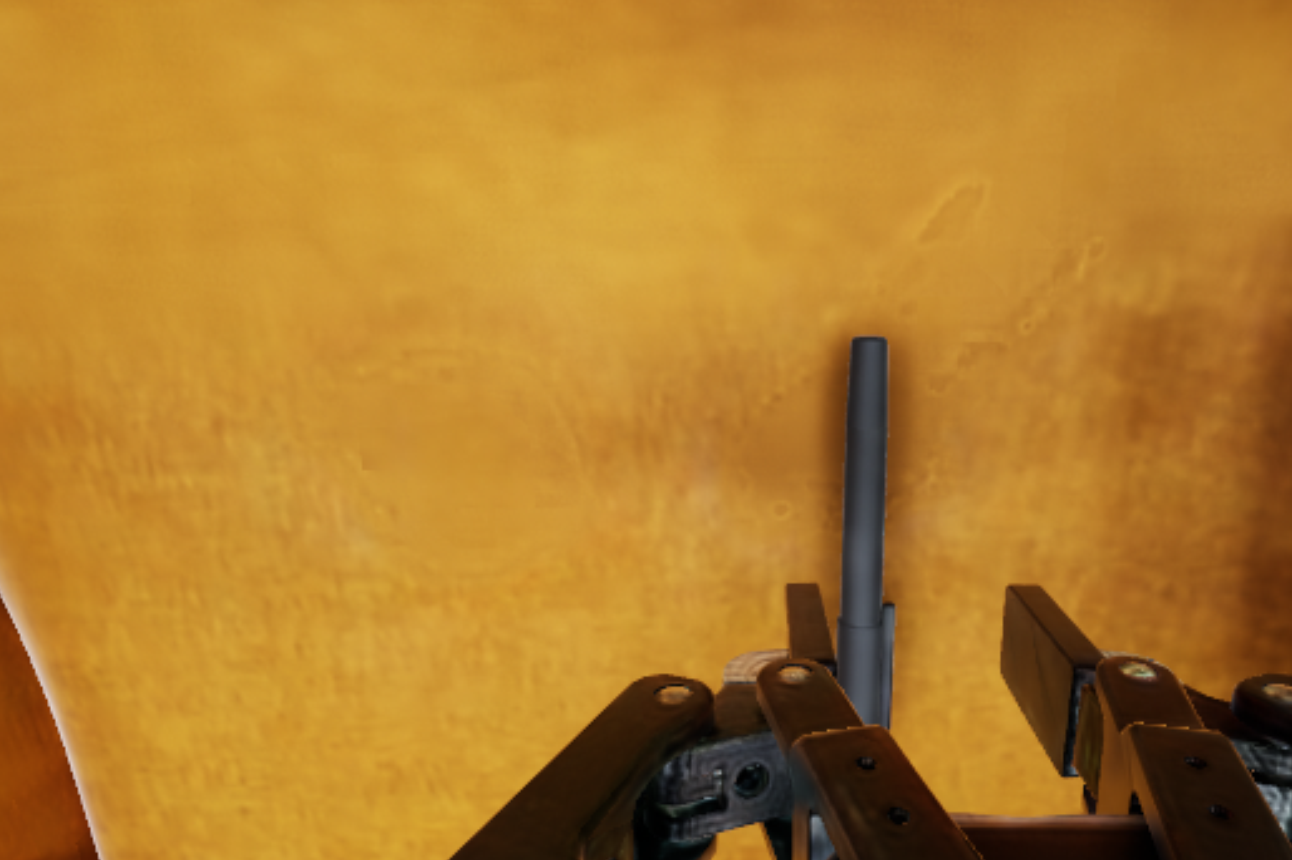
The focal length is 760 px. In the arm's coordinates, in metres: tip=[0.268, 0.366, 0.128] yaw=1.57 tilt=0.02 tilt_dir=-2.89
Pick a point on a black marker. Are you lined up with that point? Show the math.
Black marker: at (868, 496)
Going straight down, the gripper lands at: (869, 543)
Error right in the image ≈ 0.000 m
Error up in the image ≈ 0.015 m
Image right, in the arm's axes = (cos(yaw), sin(yaw)) = (cos(1.57), sin(1.57)) = (0.001, 1.000)
Image up, in the arm's axes = (-sin(yaw), cos(yaw)) = (-1.000, 0.001)
Move = error right × image right + error up × image up = 0.000 × (0.001, 1.000) + 0.015 × (-1.000, 0.001) = (-0.015, 0.000) m
Goal = tip + move = (0.268, 0.366) + (-0.015, 0.000) = (0.253, 0.366) m
Length of the move = √((-0.015)² + 0.000²) = 0.015 m
Lined up (within 0.02 m)? 0.015 < 0.02, so yes
